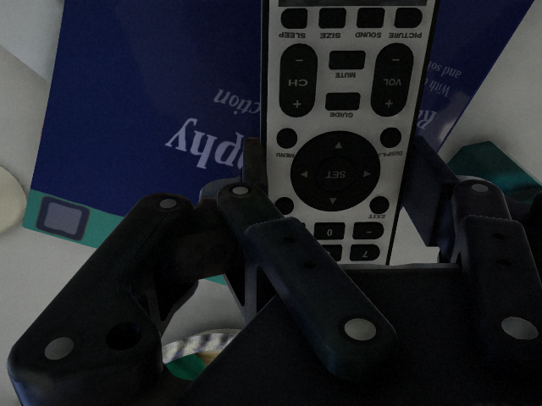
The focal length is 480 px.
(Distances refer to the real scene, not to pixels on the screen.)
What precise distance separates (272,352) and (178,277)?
4.8 cm

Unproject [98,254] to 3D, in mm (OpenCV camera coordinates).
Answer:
(-36, 11, 99)

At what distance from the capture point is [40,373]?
0.241ft

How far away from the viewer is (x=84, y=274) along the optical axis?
0.306ft

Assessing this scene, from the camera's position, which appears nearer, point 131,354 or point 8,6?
point 131,354

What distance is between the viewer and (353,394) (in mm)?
74

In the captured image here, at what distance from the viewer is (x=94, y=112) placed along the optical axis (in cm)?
21.6

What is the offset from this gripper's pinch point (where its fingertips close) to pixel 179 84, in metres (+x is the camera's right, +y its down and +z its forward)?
(-0.061, -0.036, 0.039)

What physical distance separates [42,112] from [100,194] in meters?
0.07

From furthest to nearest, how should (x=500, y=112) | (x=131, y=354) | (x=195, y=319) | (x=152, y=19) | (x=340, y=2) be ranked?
(x=195, y=319), (x=500, y=112), (x=152, y=19), (x=340, y=2), (x=131, y=354)

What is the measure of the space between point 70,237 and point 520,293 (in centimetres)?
22.2

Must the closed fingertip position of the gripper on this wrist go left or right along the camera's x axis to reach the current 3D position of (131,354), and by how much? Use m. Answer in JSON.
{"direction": "left", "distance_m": 0.043}

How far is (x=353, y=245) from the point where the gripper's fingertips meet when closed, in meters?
0.03

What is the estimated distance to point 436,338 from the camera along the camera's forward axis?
8.4 cm

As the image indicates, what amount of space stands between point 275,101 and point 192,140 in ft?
0.29

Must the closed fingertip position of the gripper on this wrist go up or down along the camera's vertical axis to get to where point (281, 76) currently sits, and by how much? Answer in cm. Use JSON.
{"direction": "up", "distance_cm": 2.1}

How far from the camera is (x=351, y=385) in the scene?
0.247 feet

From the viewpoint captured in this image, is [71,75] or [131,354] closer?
[131,354]

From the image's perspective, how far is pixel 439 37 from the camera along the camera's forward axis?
0.21 metres

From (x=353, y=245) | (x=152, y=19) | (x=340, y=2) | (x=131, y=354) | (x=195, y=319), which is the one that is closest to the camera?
(x=131, y=354)

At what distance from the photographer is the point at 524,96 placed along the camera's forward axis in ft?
0.89

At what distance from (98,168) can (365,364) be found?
191 millimetres

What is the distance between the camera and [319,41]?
138mm

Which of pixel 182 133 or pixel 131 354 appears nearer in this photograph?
pixel 131 354

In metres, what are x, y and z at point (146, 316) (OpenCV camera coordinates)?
(-0.022, 0.020, 0.084)

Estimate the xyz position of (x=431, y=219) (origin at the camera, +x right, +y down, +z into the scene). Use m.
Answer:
(0.047, 0.005, 0.143)
